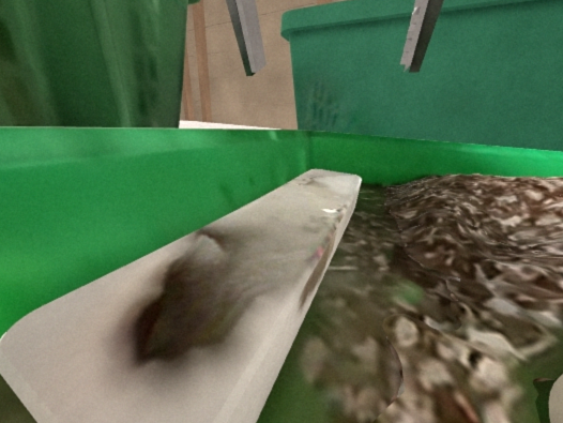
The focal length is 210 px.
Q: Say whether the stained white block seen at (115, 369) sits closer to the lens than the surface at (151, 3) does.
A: yes
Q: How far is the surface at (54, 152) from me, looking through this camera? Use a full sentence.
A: Relative to the camera, the surface at (54, 152) sits at a depth of 70mm.
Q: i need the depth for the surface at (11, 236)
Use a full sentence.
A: From where the picture was taken, the surface at (11, 236) is about 60mm away.
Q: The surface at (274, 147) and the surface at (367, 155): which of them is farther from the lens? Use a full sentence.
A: Of the pair the surface at (274, 147) and the surface at (367, 155), the one farther out is the surface at (367, 155).
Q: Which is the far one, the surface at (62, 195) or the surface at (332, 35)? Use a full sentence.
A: Of the two, the surface at (62, 195) and the surface at (332, 35), the farther is the surface at (332, 35).
